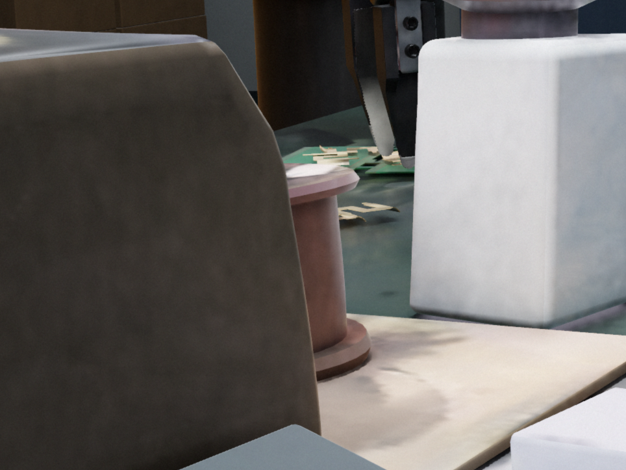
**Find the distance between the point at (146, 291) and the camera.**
~357 millimeters

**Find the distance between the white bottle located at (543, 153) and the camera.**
~518 millimeters

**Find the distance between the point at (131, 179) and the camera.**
~352 millimeters

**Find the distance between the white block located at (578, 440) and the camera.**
~388 millimeters

